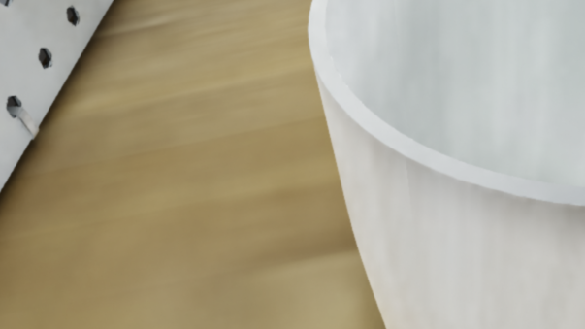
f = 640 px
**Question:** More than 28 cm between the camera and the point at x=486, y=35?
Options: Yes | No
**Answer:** No

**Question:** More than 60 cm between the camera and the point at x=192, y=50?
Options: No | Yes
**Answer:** No

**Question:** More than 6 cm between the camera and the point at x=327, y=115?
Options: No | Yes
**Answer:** Yes

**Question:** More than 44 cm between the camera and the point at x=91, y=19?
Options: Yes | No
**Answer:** No

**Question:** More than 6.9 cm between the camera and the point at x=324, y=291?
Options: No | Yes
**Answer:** Yes

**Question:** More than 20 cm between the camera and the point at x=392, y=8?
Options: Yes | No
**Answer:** No

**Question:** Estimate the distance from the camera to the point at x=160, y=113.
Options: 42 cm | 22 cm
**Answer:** 22 cm

